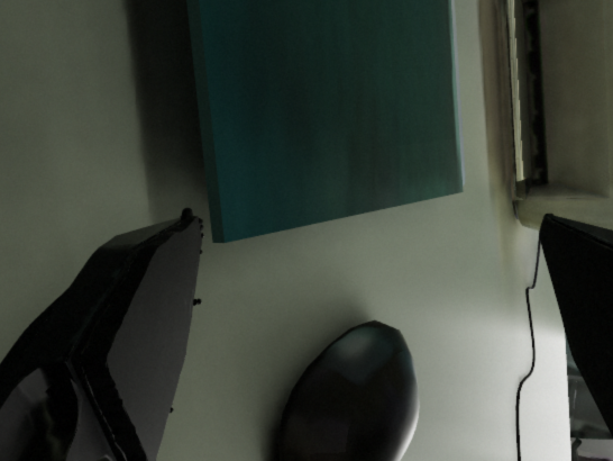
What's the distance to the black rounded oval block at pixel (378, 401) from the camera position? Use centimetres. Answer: 18.9 centimetres
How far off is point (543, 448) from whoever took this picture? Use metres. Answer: 0.784 metres
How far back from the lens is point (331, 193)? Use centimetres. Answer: 18.3 centimetres
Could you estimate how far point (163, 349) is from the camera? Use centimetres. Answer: 8.2 centimetres
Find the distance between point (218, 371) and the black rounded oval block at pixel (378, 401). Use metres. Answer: 0.071 metres
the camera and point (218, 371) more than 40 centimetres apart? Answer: no
